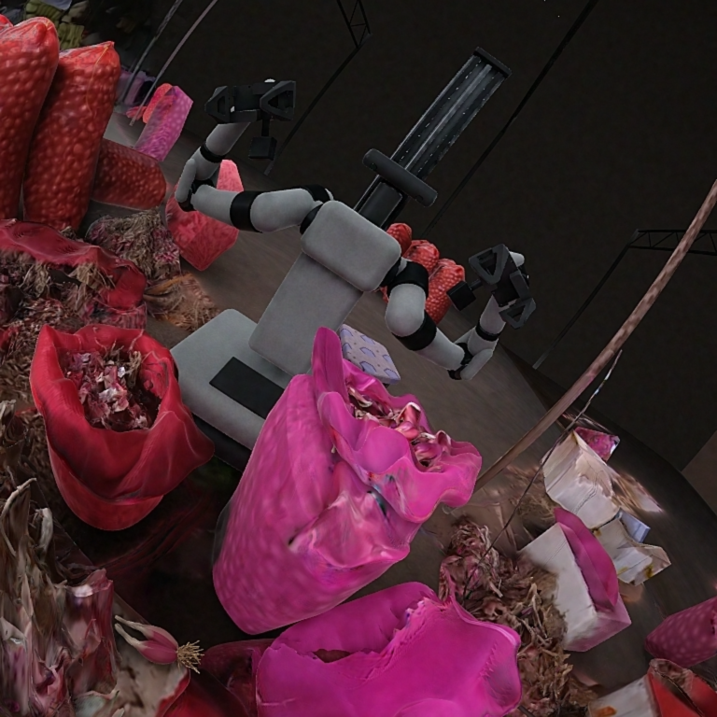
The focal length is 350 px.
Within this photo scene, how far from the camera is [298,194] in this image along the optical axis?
0.682m

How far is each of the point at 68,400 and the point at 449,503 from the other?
495 mm

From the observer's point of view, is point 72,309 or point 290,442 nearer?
point 290,442

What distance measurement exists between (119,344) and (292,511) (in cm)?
48.9

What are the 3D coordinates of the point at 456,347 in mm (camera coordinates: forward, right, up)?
(860, 245, 27)

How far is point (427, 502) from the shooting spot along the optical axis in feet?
1.155

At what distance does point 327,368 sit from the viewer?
1.738ft

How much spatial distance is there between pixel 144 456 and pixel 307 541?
25.4 centimetres

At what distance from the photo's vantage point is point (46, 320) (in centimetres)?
70.8

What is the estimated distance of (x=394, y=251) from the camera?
709mm

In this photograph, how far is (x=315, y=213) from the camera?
2.297 feet

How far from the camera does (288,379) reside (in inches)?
37.93

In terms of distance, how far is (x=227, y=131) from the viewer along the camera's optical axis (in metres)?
0.604

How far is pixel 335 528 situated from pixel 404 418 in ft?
0.663

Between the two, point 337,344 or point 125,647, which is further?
point 337,344

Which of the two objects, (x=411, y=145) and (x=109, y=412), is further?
(x=411, y=145)

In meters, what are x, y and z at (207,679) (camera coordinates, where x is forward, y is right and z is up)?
(0.322, -0.213, -0.453)
